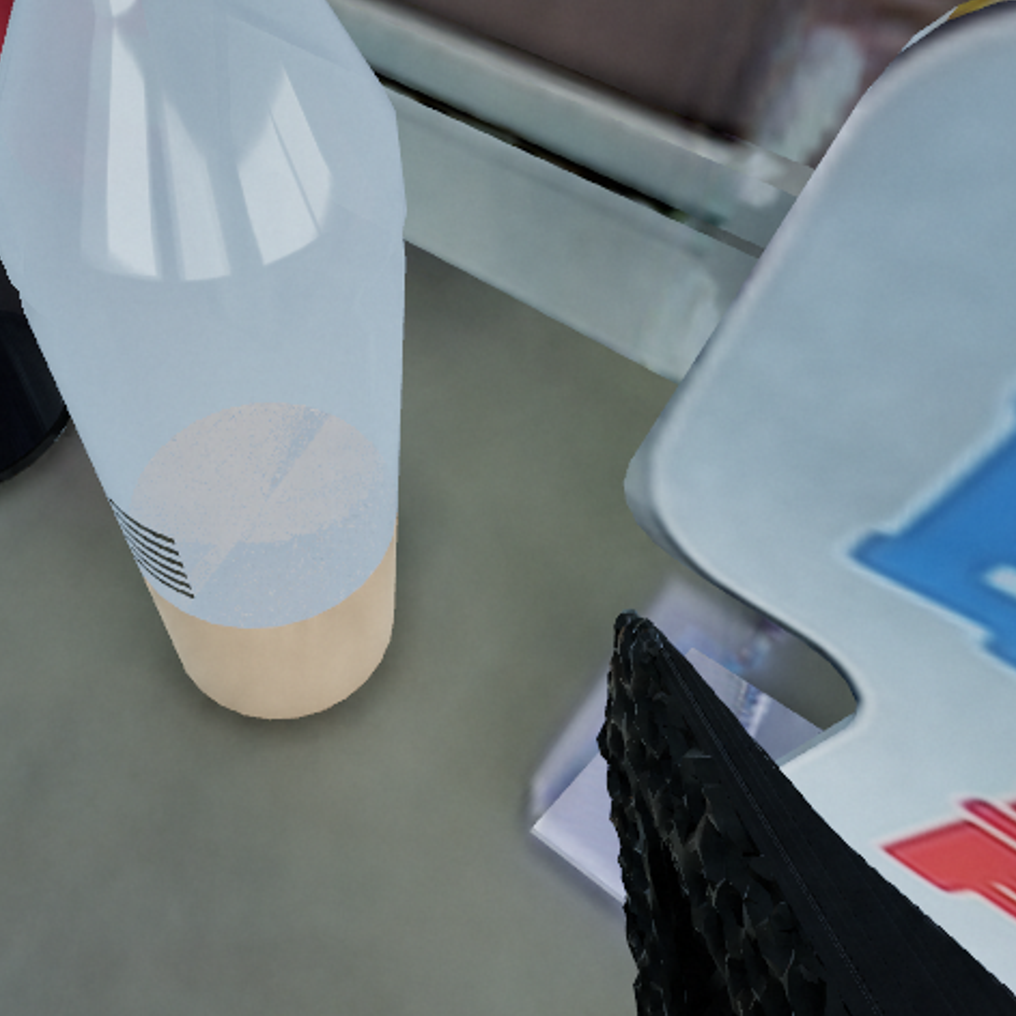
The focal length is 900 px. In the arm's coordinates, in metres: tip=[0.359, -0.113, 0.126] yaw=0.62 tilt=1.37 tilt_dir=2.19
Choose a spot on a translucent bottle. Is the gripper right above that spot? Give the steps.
Translucent bottle: at (263, 287)
Going straight down, the gripper lands at: (330, 889)
Error right in the picture ≈ -0.002 m
Error up in the picture ≈ 0.045 m
Picture right, in the arm's axes = (cos(yaw), sin(yaw)) = (cos(0.62), sin(0.62)) = (0.814, 0.581)
Picture up, in the arm's axes = (-sin(yaw), cos(yaw)) = (-0.581, 0.814)
Move = error right × picture right + error up × picture up = -0.002 × (0.814, 0.581) + 0.045 × (-0.581, 0.814) = (-0.028, 0.035) m
Target = tip + move = (0.359, -0.113) + (-0.028, 0.035) = (0.331, -0.078) m
Length of the move = √((-0.028)² + 0.035²) = 0.045 m
Lined up (within 0.02 m)? 0.045 ≥ 0.02, so no
